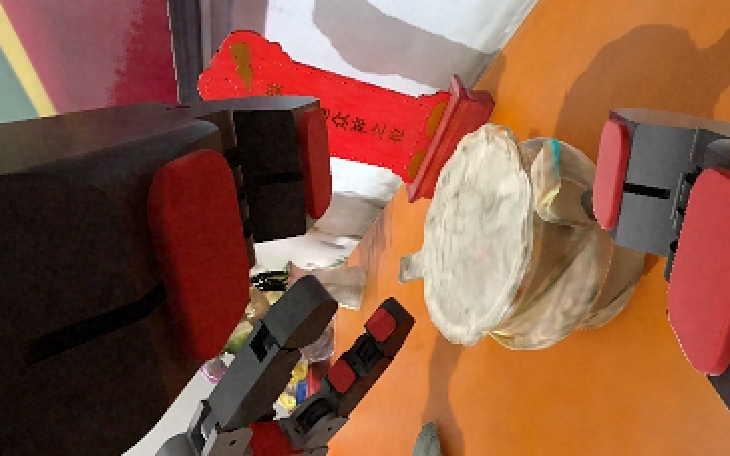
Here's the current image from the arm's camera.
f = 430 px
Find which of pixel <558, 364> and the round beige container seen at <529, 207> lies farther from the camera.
Pixel <558, 364>
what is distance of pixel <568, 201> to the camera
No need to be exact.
Approximately 24 cm
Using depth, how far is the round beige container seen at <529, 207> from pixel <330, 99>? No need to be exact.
Approximately 36 cm
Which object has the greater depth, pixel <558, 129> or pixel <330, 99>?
Pixel <330, 99>
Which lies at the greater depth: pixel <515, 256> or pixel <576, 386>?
Pixel <576, 386>
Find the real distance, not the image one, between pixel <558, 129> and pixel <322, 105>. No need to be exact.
Approximately 28 cm
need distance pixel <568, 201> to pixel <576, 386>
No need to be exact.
Approximately 17 cm
